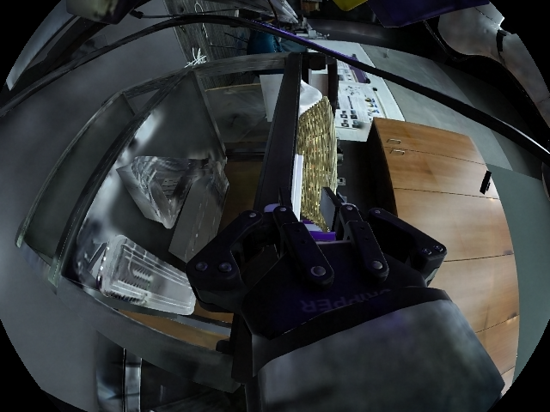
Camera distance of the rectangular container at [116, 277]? 22 centimeters
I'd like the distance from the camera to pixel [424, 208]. 100 centimeters
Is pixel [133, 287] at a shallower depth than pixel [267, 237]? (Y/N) N
